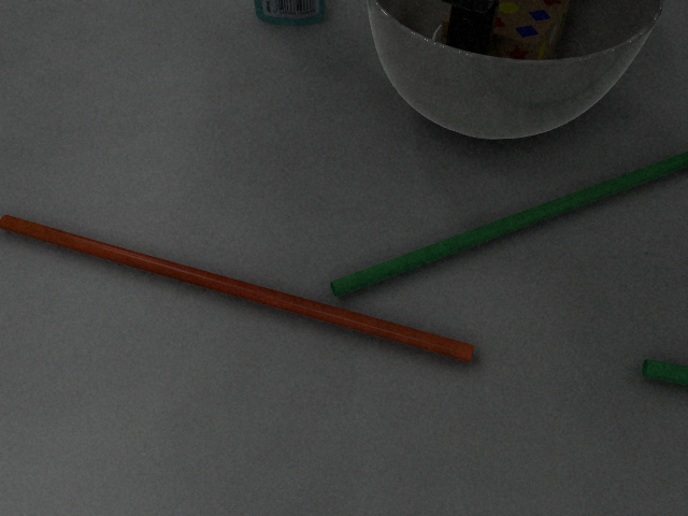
[request] Calculate the distance from the spot at pixel (300,262) to the green straw @ (393,269).
[reply] Around 48mm
[request] depth check: the spot at pixel (245,208) beyond the spot at pixel (635,334)? Write 1 for yes and 0 for no.
[reply] 1
[request] What distance is the orange straw @ (440,348) from the camera at?
[reply] Around 306mm
[request] i need the depth for the green straw @ (393,269)
[reply] Around 334mm
[request] Is the spot at pixel (163,267) more than 200mm from where the picture was taken? Write 1 for yes and 0 for no.
[reply] 1
[request] Need depth of the spot at pixel (300,262) from the camera.
[reply] Around 346mm
[request] Q: distance between the orange straw @ (440,348) and the spot at pixel (635,334)?
[reply] Around 92mm
[request] Guess how far the spot at pixel (303,375) is from the lens.
[reply] Around 306mm
